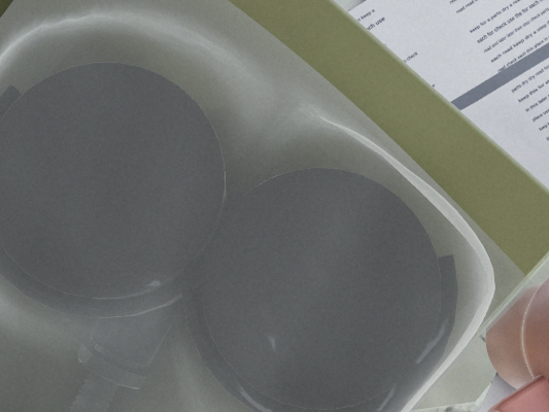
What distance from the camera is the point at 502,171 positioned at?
6.13 inches

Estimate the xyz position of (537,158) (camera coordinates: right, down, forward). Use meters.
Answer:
(0.179, -0.033, 0.510)

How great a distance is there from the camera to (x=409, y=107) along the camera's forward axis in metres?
0.157

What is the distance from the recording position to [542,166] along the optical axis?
1.671ft

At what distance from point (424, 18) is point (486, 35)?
45mm

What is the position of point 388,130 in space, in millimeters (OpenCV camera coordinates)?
(24, -16, 156)

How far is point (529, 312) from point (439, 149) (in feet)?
1.032

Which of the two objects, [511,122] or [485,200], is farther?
[511,122]

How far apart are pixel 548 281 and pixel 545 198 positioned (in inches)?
11.99

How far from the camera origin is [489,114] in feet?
1.687

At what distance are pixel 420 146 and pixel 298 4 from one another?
0.040 meters

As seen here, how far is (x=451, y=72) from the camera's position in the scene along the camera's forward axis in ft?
1.700

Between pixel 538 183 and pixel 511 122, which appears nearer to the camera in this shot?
pixel 538 183

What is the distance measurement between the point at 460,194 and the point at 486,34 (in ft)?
1.318

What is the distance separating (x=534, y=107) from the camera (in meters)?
0.516

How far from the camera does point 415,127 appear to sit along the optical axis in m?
0.156

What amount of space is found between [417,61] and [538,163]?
10.8 cm

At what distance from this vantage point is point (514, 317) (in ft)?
1.606

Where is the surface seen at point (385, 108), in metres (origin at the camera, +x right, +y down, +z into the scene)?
(0.023, -0.020, 0.156)

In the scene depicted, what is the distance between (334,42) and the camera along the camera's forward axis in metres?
0.158

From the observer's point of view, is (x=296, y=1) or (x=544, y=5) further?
(x=544, y=5)
